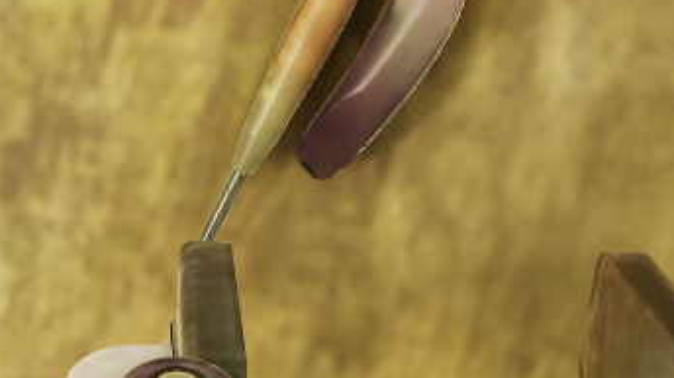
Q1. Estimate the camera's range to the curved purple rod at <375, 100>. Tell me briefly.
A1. That's 219 millimetres.

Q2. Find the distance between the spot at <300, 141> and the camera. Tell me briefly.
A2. It's 231 millimetres away.

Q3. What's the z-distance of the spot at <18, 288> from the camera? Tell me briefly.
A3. About 242 millimetres from the camera.

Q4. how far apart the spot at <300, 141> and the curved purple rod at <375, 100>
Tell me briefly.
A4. It's about 19 millimetres.

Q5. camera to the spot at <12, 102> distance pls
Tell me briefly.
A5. Somewhere near 231 millimetres.

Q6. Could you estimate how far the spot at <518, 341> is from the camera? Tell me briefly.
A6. Looks like 250 millimetres.

